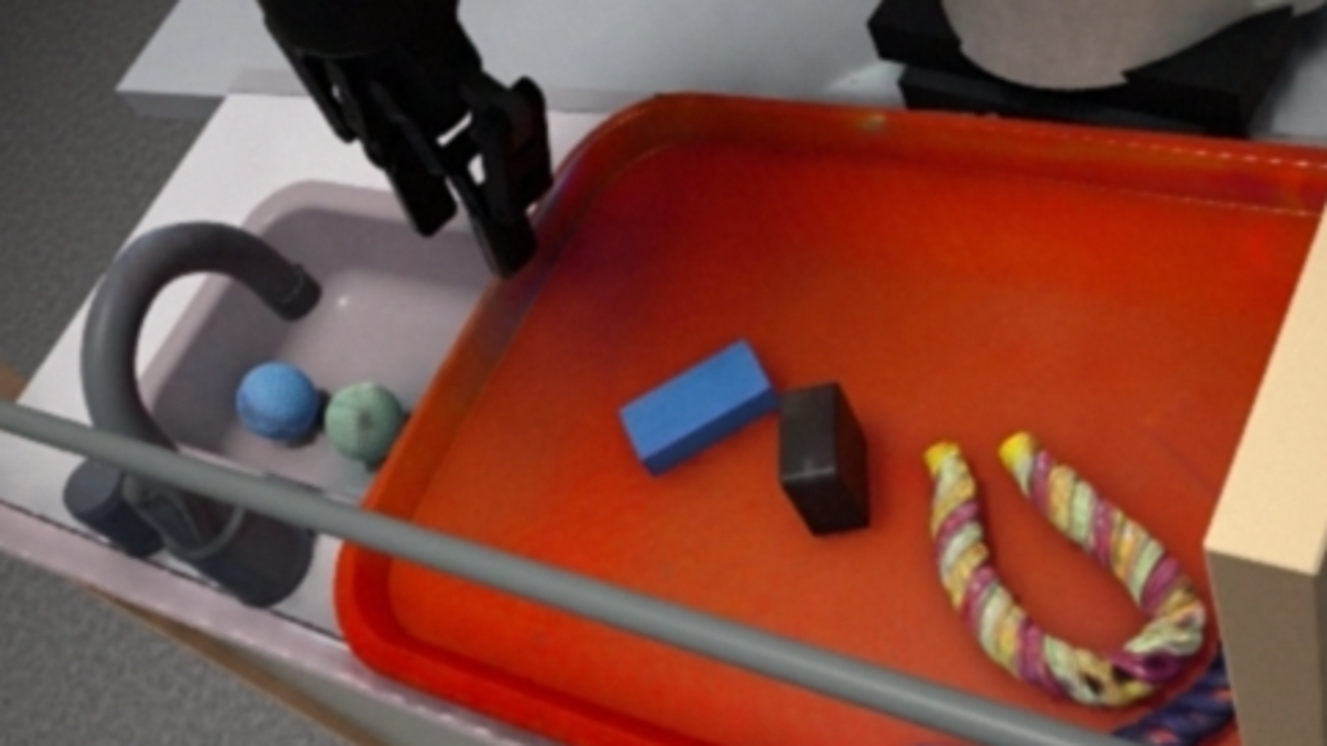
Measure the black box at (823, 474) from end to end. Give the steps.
True size ≈ 5.6 cm
Opposite edges: (818, 385), (827, 533)
Size in pixels = √((827 - 818)² + (533 - 385)²) = 148 px
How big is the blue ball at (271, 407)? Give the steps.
True size ≈ 4.0 cm
Opposite edges: (250, 429), (305, 374)
Size in pixels = √((305 - 250)² + (429 - 374)²) = 78 px
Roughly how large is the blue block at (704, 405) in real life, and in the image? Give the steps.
True size ≈ 6.1 cm
Opposite edges: (633, 446), (765, 371)
Size in pixels = √((765 - 633)² + (446 - 371)²) = 152 px
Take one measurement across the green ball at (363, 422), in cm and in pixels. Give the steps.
True size ≈ 3.9 cm
Opposite edges: (338, 448), (393, 393)
Size in pixels = √((393 - 338)² + (448 - 393)²) = 78 px
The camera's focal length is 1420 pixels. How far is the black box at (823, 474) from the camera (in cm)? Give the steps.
Depth = focal length · true size / size in pixels = 1420 · 5.6 / 148 = 53.7 cm
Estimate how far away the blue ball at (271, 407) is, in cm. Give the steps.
Depth = focal length · true size / size in pixels = 1420 · 4.0 / 78 = 72.8 cm
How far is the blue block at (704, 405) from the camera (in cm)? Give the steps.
Depth = focal length · true size / size in pixels = 1420 · 6.1 / 152 = 57.0 cm
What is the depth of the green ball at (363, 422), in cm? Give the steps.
Depth = focal length · true size / size in pixels = 1420 · 3.9 / 78 = 71.0 cm
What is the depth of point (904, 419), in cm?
55.2
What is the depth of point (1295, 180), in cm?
52.8
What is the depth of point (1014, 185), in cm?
58.7
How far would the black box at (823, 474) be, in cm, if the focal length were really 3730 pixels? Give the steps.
Depth = focal length · true size / size in pixels = 3730 · 5.6 / 148 = 141.1 cm
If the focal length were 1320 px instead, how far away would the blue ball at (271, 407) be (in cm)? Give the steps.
Depth = focal length · true size / size in pixels = 1320 · 4.0 / 78 = 67.7 cm
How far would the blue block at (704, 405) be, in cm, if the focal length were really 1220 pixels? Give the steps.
Depth = focal length · true size / size in pixels = 1220 · 6.1 / 152 = 49.0 cm
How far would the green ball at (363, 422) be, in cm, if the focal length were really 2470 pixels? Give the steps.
Depth = focal length · true size / size in pixels = 2470 · 3.9 / 78 = 123.5 cm
